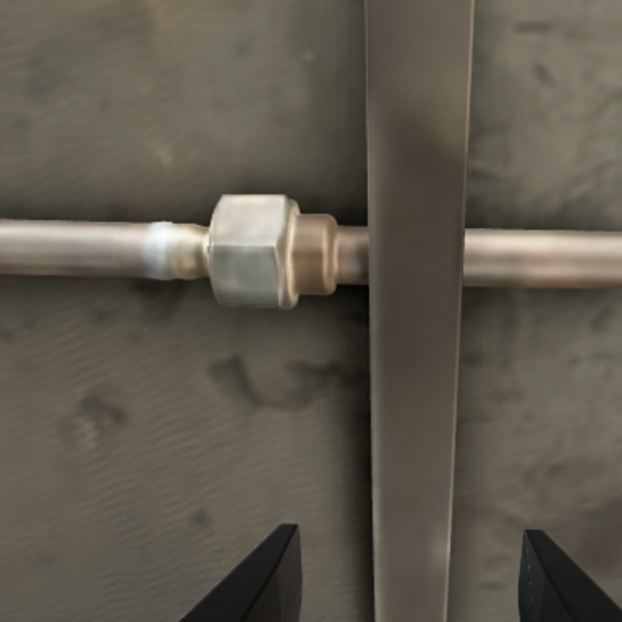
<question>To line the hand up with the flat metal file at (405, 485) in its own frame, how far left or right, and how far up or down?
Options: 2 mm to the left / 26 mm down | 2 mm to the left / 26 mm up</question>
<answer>2 mm to the left / 26 mm down</answer>
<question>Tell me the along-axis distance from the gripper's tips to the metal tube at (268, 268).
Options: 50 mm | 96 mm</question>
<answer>50 mm</answer>
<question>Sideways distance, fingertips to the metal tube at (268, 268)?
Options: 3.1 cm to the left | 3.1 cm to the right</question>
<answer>3.1 cm to the left</answer>
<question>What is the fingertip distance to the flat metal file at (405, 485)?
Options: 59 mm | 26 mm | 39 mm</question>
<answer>59 mm</answer>
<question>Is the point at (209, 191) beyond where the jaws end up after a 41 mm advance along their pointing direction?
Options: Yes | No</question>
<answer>Yes</answer>
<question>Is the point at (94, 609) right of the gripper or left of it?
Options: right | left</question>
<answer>left</answer>
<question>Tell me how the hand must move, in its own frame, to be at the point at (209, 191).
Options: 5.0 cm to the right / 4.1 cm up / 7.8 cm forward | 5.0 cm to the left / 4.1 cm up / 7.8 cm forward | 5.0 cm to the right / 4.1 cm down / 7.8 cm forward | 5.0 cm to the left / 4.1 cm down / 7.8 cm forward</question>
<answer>5.0 cm to the left / 4.1 cm up / 7.8 cm forward</answer>
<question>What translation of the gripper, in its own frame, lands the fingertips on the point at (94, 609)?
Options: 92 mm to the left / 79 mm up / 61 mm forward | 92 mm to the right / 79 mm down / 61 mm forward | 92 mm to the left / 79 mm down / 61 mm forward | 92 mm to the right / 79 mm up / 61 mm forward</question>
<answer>92 mm to the left / 79 mm down / 61 mm forward</answer>
